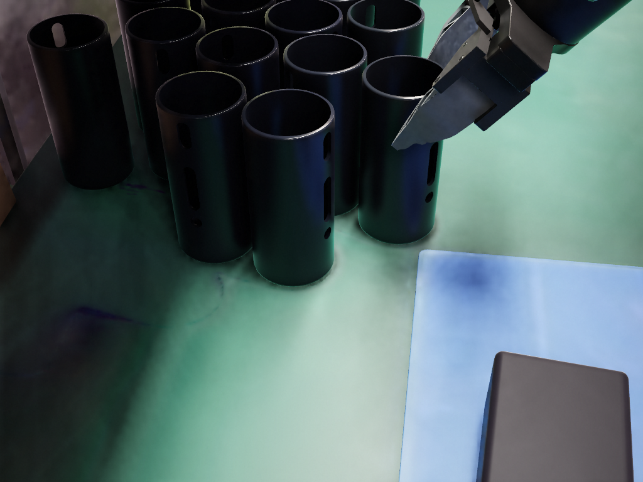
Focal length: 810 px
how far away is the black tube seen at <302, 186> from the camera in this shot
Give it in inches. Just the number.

17.9

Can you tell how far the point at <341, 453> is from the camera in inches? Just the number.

16.3

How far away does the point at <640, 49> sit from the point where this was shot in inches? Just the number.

28.9

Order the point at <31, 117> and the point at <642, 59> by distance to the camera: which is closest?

point at <31, 117>

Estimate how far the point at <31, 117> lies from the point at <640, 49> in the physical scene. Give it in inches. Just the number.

20.8

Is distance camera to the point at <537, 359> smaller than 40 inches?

Yep.

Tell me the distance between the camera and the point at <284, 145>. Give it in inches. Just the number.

17.1

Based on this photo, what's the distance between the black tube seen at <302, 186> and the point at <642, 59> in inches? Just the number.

16.4

